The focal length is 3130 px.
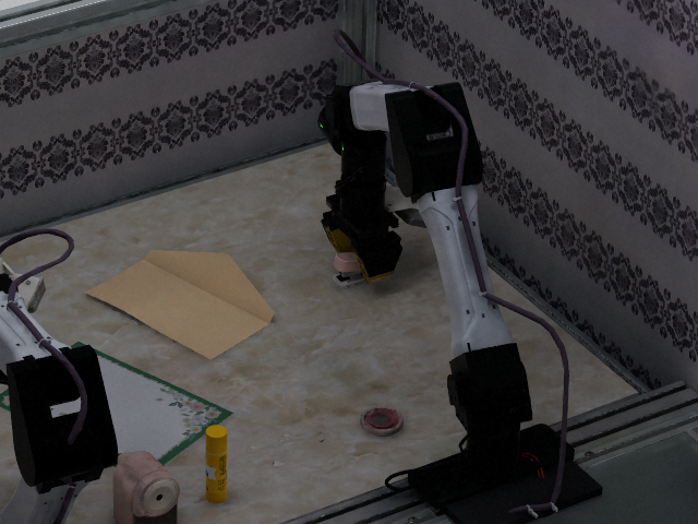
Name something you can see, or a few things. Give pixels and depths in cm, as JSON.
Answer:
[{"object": "tan envelope", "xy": [203, 297], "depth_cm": 401.1}, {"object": "yellow glue stick", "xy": [214, 478], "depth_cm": 362.9}]

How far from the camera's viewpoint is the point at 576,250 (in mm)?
4021

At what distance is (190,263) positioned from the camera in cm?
404.9

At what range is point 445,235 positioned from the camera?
365.5 centimetres

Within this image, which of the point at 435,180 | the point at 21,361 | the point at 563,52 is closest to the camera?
the point at 21,361

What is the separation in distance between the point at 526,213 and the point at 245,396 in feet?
1.66

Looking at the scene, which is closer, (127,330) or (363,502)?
(363,502)

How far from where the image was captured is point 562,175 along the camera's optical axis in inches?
157.55

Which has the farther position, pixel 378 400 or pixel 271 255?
pixel 271 255

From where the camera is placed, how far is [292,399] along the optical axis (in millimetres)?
3830

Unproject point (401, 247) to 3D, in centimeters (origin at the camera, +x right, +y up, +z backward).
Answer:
(6.8, 1.9, -399.5)

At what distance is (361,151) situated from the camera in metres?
3.92

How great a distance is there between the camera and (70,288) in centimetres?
402.2

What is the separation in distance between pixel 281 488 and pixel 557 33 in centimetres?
69.2

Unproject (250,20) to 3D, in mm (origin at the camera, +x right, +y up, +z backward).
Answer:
(-133, 326, -4225)

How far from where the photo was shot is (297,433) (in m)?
3.77

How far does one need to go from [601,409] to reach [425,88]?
46.0 centimetres

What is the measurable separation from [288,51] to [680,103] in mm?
741
